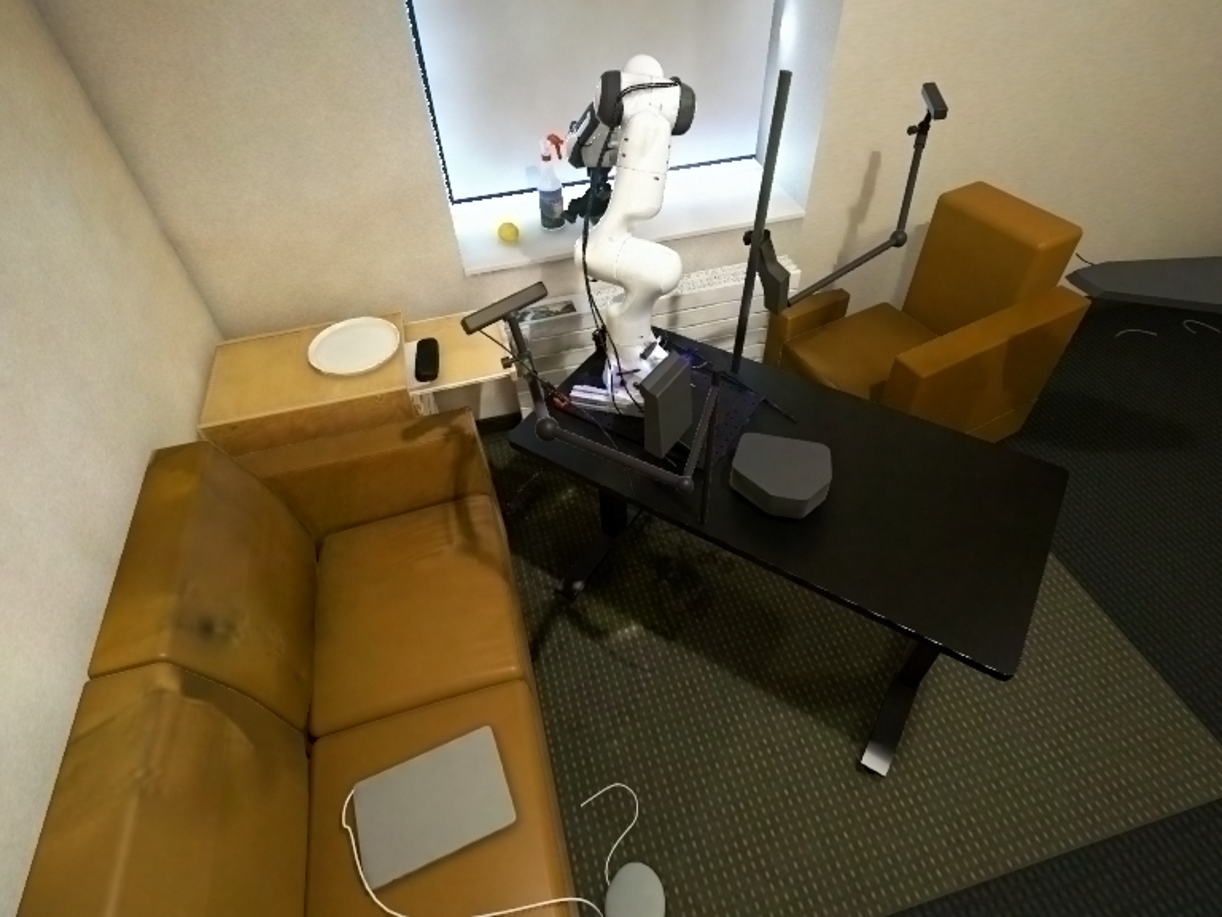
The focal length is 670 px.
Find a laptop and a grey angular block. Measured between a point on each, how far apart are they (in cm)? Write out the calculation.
Laptop: at (392, 817), depth ≈ 134.5 cm
Grey angular block: at (790, 483), depth ≈ 142.9 cm
Gap across the image ≈ 106.3 cm
Depth gap = 142.9 - 134.5 = 8.4 cm
Distance = √(gap across the image² + depth gap²) = √(106.3² + 8.4²) = 106.6 cm
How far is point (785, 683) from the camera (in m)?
1.984
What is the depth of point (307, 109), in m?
1.741
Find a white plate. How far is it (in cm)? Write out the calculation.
Position in the image: (333, 354)
Opposite edges: (308, 358), (399, 335)
Apparent size = √((399 - 308)² + (358 - 335)²) = 94 px
Actual size ≈ 26.3 cm
Distance = focal length × actual size / apparent size = 670 × 26.3 / 94 = 187.5 cm
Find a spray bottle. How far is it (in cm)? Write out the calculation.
Position in the image: (551, 209)
Opposite edges: (546, 162), (554, 230)
Apparent size = √((554 - 546)² + (230 - 162)²) = 68 px
Actual size ≈ 22.1 cm
Distance = focal length × actual size / apparent size = 670 × 22.1 / 68 = 217.8 cm
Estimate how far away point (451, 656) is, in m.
1.593
